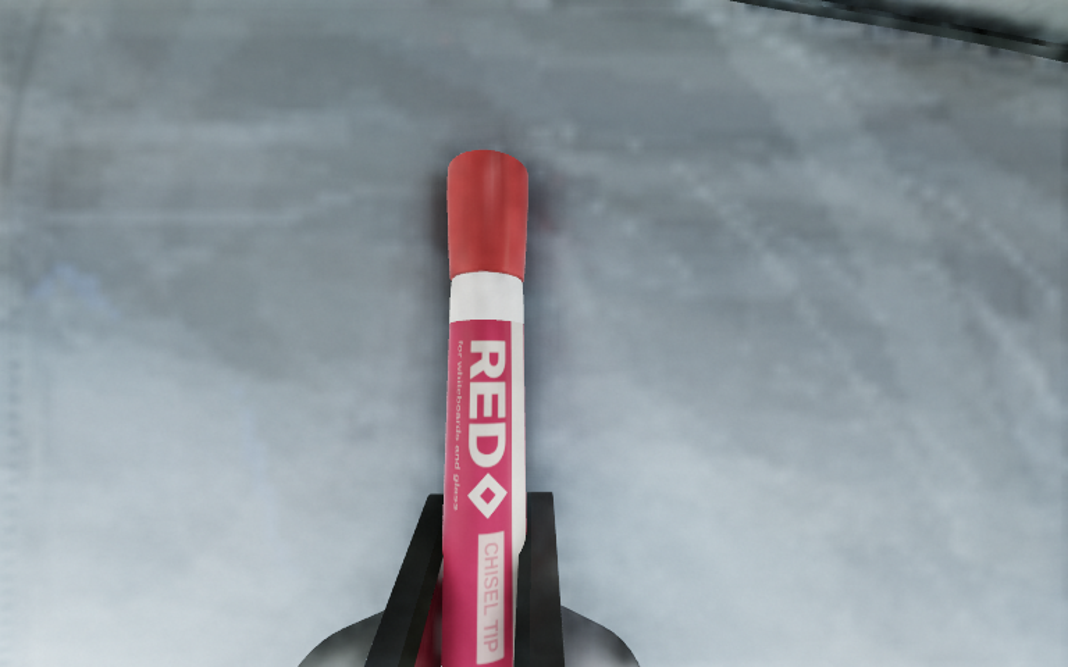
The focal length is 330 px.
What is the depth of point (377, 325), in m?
0.08
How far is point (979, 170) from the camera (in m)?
0.08
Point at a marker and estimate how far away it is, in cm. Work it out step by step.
Pixel: (495, 331)
Edges: (445, 469), (525, 470)
Apparent span = √((525 − 445)² + (470 − 469)²) = 80 px
True span ≈ 1.6 cm
Depth = focal length × true span / apparent span = 330 × 1.6 / 80 = 6.6 cm
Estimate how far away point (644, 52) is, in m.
0.08
